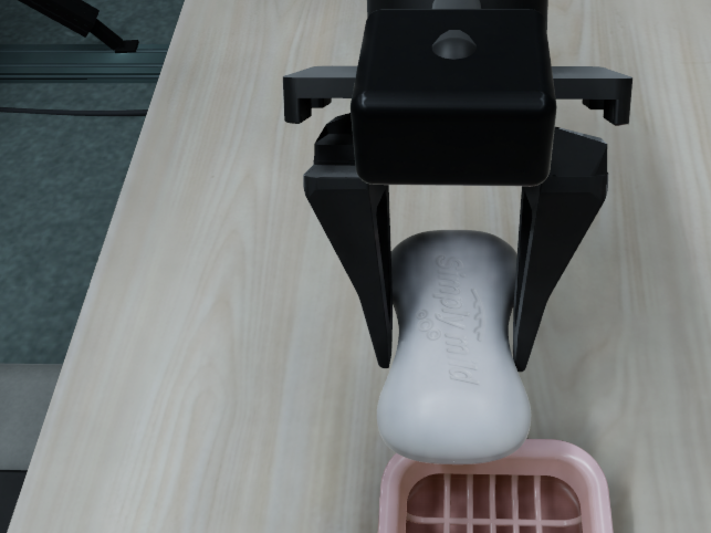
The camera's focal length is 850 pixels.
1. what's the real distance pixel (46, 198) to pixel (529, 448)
1189 mm
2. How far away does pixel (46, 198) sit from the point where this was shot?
1358 mm
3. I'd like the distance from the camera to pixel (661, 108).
469 mm
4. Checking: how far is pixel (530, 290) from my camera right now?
268 mm
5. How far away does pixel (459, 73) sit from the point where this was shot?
174 mm
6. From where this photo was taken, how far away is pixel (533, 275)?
265 mm
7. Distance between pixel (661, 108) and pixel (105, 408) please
333 mm
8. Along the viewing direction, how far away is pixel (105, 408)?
385 mm
